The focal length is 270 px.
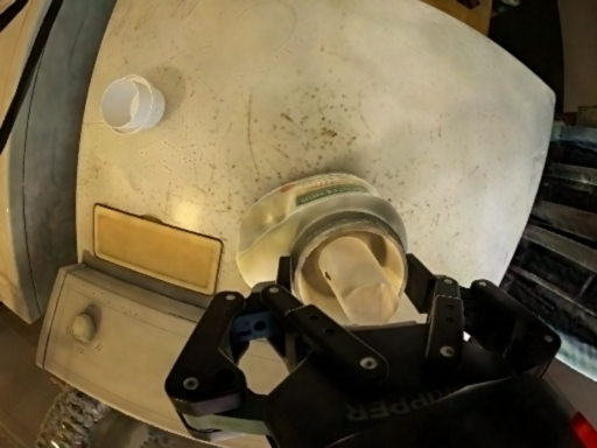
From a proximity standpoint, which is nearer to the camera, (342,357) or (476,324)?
(342,357)

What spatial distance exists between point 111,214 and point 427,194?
0.45 meters

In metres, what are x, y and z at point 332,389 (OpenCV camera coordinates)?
(0.009, 0.045, 0.063)

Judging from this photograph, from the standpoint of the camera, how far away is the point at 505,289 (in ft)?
1.35

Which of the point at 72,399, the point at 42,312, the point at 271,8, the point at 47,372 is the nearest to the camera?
the point at 271,8

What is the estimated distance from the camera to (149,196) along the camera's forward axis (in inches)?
12.91

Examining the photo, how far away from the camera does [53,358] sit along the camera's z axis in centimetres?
24.3

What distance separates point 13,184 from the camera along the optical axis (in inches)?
9.56

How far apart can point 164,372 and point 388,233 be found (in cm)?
33.1

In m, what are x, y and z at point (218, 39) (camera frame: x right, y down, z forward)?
(-0.101, -0.233, 0.270)

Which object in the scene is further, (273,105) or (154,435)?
(154,435)

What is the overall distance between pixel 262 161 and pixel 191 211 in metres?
0.12

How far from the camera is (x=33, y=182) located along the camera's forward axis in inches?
11.37

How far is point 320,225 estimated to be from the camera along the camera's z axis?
14.9 centimetres

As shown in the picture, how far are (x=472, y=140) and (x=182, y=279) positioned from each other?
0.46 m

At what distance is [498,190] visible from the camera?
0.33 meters

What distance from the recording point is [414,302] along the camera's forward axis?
136 millimetres
